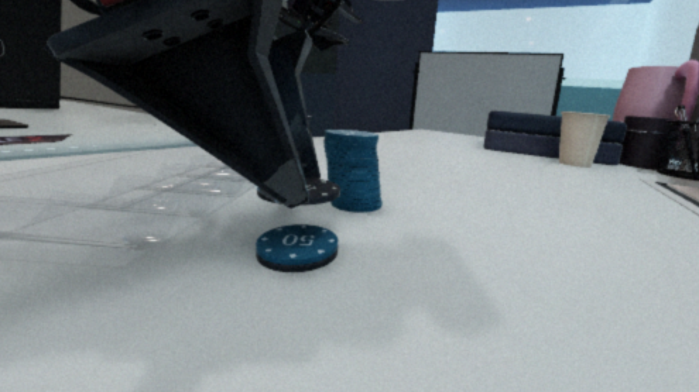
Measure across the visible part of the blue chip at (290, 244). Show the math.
True size ≈ 3.7 cm
Edge pixels: (255, 244), (337, 244)
Size in the image = 337 - 255 = 82 px
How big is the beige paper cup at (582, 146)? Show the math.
True size ≈ 9.5 cm
Edge pixels: (581, 167), (585, 112)
Size in the image = √((585 - 581)² + (167 - 112)²) = 55 px
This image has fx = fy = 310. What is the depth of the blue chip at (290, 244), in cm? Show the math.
Distance = focal length × true size / size in the image = 310 × 3.7 / 82 = 14.0 cm
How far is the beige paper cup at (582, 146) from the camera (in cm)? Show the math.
Distance = focal length × true size / size in the image = 310 × 9.5 / 55 = 53.5 cm
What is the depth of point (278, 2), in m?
0.105
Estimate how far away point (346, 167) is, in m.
0.210
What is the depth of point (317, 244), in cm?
14.8
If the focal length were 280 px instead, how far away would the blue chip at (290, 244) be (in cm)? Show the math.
Distance = focal length × true size / size in the image = 280 × 3.7 / 82 = 12.6 cm
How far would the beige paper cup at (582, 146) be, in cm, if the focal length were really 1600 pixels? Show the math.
Distance = focal length × true size / size in the image = 1600 × 9.5 / 55 = 276.4 cm
